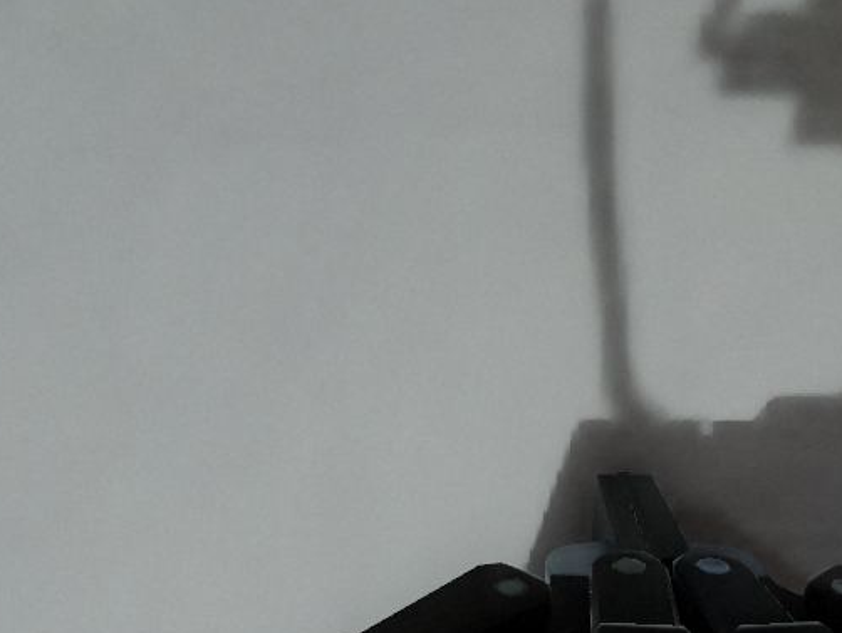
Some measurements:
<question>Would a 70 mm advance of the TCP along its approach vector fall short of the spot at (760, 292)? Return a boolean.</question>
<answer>False</answer>
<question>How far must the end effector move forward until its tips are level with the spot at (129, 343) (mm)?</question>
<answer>36 mm</answer>
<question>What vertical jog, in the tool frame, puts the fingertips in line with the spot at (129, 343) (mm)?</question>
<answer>Up: 29 mm</answer>
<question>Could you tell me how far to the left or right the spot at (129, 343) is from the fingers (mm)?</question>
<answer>Left: 109 mm</answer>
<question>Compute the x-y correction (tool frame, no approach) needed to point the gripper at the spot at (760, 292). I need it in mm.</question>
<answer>Right: 40 mm / up: 38 mm</answer>
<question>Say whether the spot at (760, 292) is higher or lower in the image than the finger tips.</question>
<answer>Higher</answer>
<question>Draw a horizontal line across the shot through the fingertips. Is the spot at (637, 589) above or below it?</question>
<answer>Below</answer>
